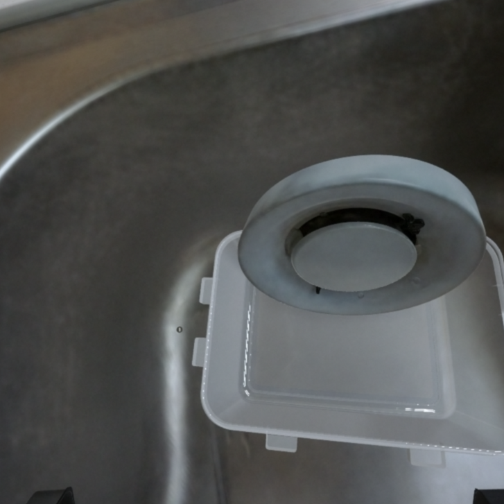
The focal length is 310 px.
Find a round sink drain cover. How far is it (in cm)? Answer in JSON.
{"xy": [426, 222], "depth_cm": 17.1}
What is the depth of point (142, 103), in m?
0.15
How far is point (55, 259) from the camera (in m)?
0.17
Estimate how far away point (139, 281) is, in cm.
24.6
